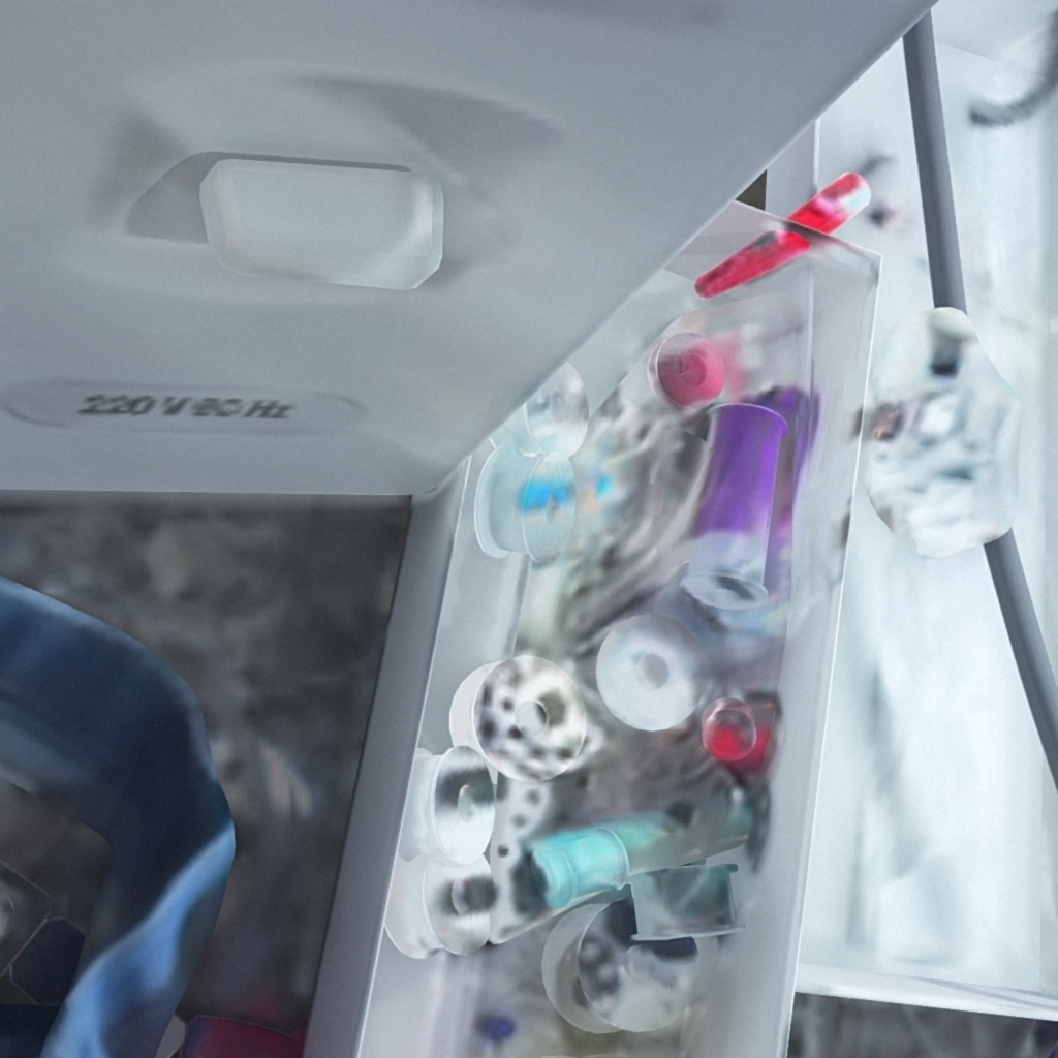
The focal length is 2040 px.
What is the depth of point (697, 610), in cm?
36.7
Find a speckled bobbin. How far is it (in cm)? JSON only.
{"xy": [559, 740], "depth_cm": 35.2}
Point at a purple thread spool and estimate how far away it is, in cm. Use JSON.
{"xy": [728, 566], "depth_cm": 35.6}
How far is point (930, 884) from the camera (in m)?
0.401
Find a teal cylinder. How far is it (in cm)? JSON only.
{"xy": [589, 864], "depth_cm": 34.2}
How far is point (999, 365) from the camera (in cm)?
43.3
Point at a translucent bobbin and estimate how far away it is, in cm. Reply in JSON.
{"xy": [627, 996], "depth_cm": 34.5}
